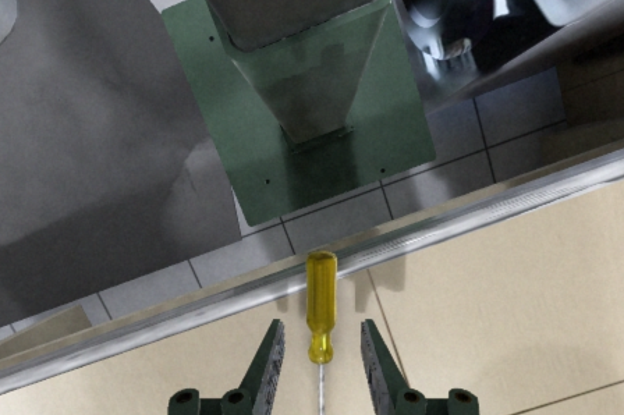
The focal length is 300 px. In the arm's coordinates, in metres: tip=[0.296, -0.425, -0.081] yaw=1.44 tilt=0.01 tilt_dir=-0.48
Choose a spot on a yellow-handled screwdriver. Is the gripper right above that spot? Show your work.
Yellow-handled screwdriver: at (326, 273)
Where the gripper would land: (322, 324)
Gap right in the picture ~ 0.003 m
Gap up in the picture ~ 0.038 m
Picture right, in the arm's axes = (cos(yaw), sin(yaw)) = (cos(1.44), sin(1.44)) = (0.130, 0.991)
Picture up, in the arm's axes = (-sin(yaw), cos(yaw)) = (-0.991, 0.130)
Move = gap right * picture right + gap up * picture up = 0.003 * (0.130, 0.991) + 0.038 * (-0.991, 0.130) = (-0.037, 0.008) m
Target = tip + move = (0.296, -0.425) + (-0.037, 0.008) = (0.259, -0.417) m
Distance to move = sqrt((-0.037)**2 + 0.008**2) = 0.038 m
Lined up (within 0.02 m)? 0.038 >= 0.02, so no
